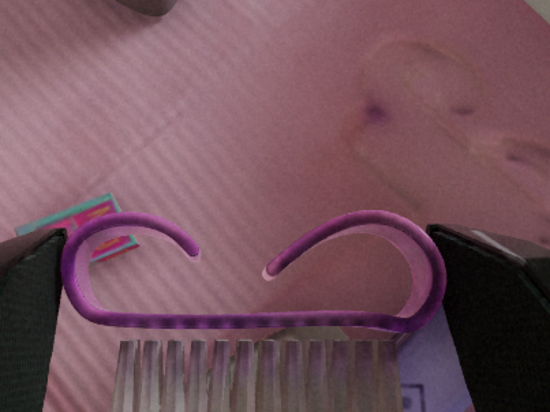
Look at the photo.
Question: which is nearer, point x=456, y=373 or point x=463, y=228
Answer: Point x=463, y=228

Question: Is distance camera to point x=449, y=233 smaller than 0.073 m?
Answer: No

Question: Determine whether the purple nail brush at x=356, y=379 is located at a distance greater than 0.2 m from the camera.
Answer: No

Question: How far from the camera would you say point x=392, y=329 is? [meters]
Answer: Around 0.098 m

